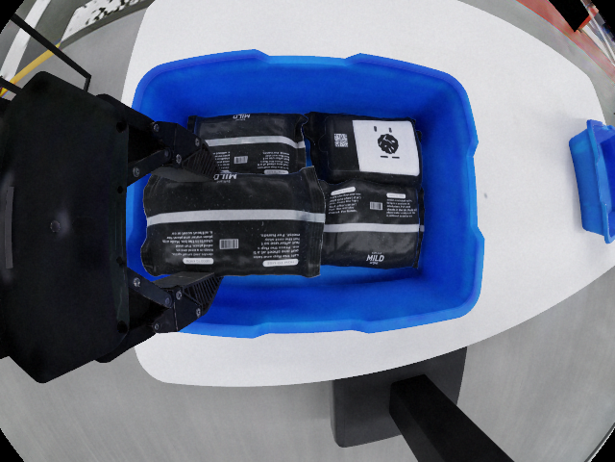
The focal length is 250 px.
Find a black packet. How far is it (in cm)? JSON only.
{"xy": [285, 217], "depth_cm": 16.7}
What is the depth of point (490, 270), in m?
0.28
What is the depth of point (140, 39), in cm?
23.9
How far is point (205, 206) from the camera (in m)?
0.16
